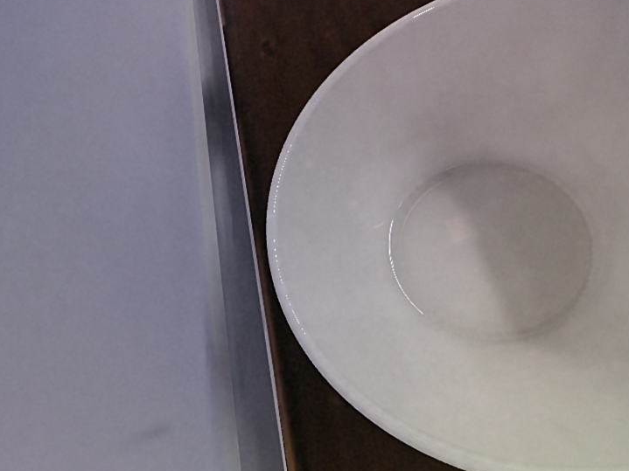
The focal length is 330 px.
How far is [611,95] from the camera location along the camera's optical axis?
9.2 centimetres

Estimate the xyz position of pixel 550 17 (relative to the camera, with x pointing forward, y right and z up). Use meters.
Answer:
(0.087, 0.063, 0.058)

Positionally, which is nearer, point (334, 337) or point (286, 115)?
point (334, 337)

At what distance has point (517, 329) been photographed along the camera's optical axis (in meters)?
0.106

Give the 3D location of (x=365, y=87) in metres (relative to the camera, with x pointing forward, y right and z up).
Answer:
(0.107, 0.016, 0.048)

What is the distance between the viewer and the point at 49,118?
14.3cm

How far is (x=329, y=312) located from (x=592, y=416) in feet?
0.210

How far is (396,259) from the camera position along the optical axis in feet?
0.424

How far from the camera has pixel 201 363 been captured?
171 mm

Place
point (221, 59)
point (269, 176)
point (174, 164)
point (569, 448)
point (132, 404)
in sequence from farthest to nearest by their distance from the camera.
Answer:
1. point (221, 59)
2. point (174, 164)
3. point (269, 176)
4. point (132, 404)
5. point (569, 448)

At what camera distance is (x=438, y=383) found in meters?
0.091

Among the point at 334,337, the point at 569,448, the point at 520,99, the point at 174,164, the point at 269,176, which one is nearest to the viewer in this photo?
the point at 569,448

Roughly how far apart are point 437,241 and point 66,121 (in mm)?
170

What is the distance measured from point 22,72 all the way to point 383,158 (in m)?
0.154

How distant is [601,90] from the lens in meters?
0.093

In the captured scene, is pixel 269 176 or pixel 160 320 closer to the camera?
pixel 160 320

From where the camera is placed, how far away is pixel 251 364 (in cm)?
18.4

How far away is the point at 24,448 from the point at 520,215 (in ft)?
0.575

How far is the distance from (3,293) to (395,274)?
13.3cm

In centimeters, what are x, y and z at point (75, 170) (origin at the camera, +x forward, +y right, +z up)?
(14.6, -10.5, 2.8)

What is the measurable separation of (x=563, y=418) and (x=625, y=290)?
46mm

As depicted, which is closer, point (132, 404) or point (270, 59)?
point (132, 404)

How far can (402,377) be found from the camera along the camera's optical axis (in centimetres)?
8.9
